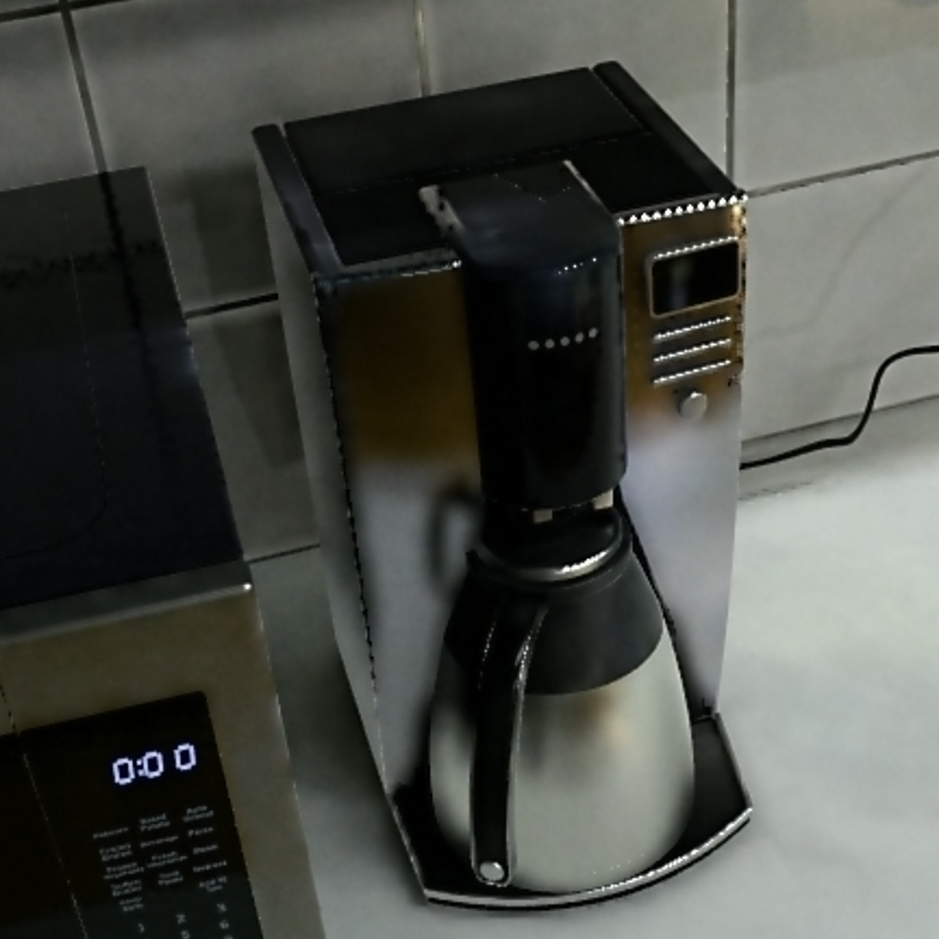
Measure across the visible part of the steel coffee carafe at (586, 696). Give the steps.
Actual span ≈ 13.5 cm
Edge pixels: (432, 696), (684, 696)
Span in the image = 684 - 432 = 252 px
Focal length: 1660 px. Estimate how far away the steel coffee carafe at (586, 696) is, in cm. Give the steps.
Depth = focal length × actual span / span in the image = 1660 × 13.5 / 252 = 88.9 cm
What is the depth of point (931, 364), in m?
1.26
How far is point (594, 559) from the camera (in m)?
0.82
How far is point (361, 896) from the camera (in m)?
0.94
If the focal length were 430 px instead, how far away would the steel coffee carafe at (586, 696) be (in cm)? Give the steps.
Depth = focal length × actual span / span in the image = 430 × 13.5 / 252 = 23.0 cm
